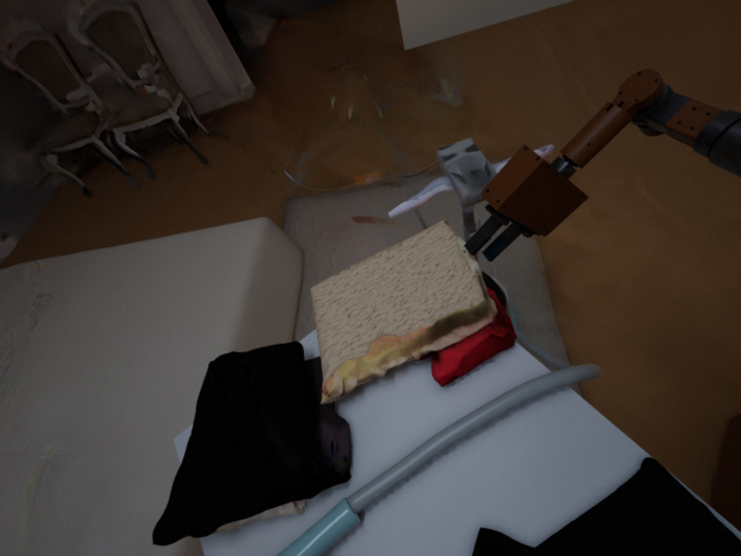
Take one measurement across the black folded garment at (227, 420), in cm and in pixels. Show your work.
Real size ≈ 24.3 cm
Edges: (208, 366), (261, 512)
Size in the image = sqrt((261 - 208)^2 + (512 - 366)^2) = 155 px
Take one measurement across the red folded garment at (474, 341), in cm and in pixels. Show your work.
Real size ≈ 17.4 cm
Edges: (436, 382), (505, 310)
Size in the image = sqrt((505 - 436)^2 + (382 - 310)^2) = 100 px
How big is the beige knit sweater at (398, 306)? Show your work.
Real size ≈ 30.8 cm
Edges: (319, 346), (479, 266)
Size in the image = sqrt((479 - 319)^2 + (346 - 266)^2) = 179 px
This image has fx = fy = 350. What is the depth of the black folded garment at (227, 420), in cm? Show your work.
Depth = focal length * real size / size in the image = 350 * 24.3 / 155 = 54.9 cm
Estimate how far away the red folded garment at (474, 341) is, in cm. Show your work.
Depth = focal length * real size / size in the image = 350 * 17.4 / 100 = 60.9 cm
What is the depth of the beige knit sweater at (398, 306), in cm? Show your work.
Depth = focal length * real size / size in the image = 350 * 30.8 / 179 = 60.2 cm
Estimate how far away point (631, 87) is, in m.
0.45
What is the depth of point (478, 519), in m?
0.47
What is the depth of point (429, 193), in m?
0.80
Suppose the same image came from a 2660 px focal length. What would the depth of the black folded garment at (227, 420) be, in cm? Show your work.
Depth = focal length * real size / size in the image = 2660 * 24.3 / 155 = 417.0 cm
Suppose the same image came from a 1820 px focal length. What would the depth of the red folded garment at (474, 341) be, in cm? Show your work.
Depth = focal length * real size / size in the image = 1820 * 17.4 / 100 = 316.7 cm
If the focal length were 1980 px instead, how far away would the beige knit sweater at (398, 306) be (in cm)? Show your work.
Depth = focal length * real size / size in the image = 1980 * 30.8 / 179 = 340.7 cm
